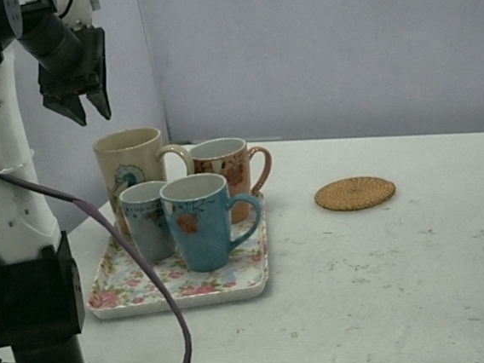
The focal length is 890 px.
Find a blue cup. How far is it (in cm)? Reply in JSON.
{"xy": [194, 219], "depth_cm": 104.5}
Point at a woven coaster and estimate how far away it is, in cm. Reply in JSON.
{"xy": [356, 195], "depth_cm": 120.5}
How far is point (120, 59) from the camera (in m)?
1.55
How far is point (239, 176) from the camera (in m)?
1.18
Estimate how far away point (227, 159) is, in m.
1.16
